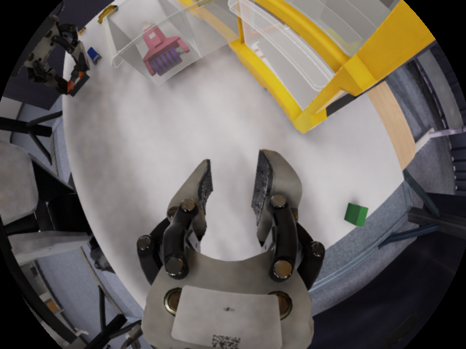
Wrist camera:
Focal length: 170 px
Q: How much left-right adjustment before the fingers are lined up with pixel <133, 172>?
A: Left by 13.8cm
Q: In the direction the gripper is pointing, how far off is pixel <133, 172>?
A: 3.9cm
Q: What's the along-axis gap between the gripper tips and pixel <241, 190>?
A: 1.8cm
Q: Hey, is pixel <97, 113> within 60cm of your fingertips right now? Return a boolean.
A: True
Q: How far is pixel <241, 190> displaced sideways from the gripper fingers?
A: Right by 0.9cm
